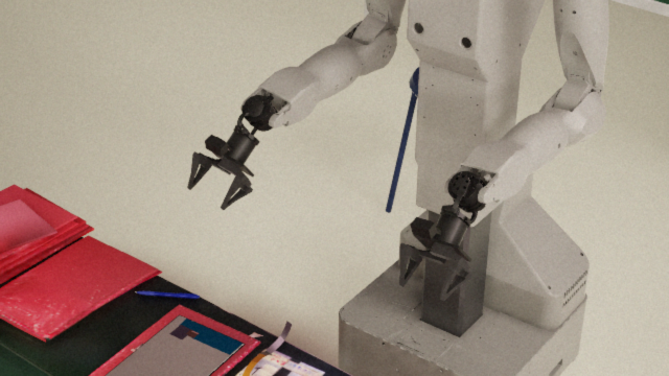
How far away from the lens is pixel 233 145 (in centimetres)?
263.8

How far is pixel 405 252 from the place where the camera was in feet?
7.79

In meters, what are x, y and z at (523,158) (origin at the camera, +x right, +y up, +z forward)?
(0.374, 0.059, 2.464)

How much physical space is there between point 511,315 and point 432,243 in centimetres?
89.9

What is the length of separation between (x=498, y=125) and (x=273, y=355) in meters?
0.85

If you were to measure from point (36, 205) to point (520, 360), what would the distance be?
123.3 cm

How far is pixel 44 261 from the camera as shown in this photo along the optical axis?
8.287 feet

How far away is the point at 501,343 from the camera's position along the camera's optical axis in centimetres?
311.8

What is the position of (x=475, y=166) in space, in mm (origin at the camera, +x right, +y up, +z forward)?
(275, 42, 2427)

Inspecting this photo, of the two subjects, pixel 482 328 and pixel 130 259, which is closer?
pixel 130 259

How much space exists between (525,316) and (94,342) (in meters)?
1.27

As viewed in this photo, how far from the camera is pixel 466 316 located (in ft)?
10.28

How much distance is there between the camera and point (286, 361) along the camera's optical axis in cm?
228.3

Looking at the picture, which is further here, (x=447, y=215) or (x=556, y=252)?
(x=556, y=252)

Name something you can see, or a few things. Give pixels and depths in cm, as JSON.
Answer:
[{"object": "flat red rectangle", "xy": [249, 347], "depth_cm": 231.3}]

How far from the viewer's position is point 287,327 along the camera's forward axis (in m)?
2.34

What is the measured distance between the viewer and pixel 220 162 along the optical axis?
2.63 metres

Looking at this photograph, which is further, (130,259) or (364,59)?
(364,59)
